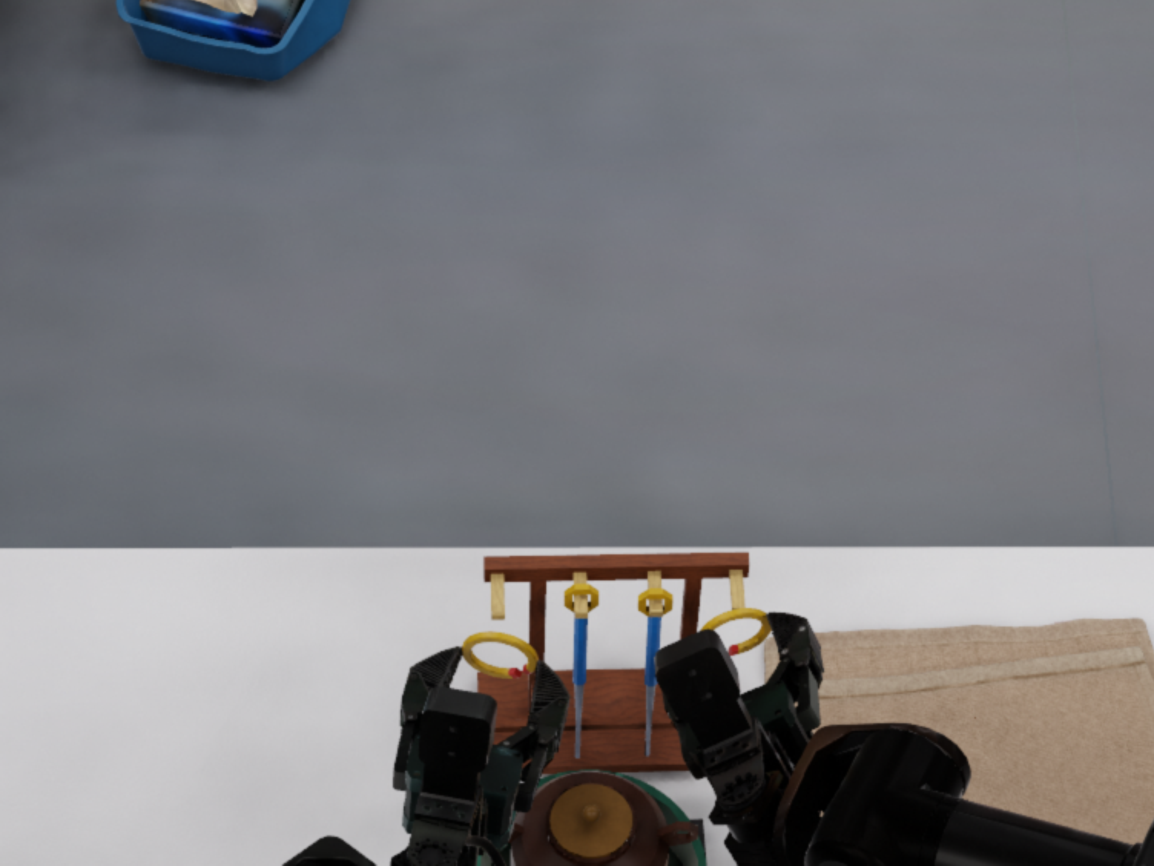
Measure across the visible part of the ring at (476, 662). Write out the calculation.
Actual span ≈ 5.6 cm
Edges: (462, 648), (537, 661)
Apparent span = √((537 − 462)² + (661 − 648)²) = 76 px
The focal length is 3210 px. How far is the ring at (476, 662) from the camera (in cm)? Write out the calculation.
Depth = focal length × actual span / apparent span = 3210 × 5.6 / 76 = 236.5 cm
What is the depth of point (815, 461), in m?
3.746
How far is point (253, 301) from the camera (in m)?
3.834
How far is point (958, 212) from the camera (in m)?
3.994
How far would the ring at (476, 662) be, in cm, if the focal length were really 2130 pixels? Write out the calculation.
Depth = focal length × actual span / apparent span = 2130 × 5.6 / 76 = 156.9 cm
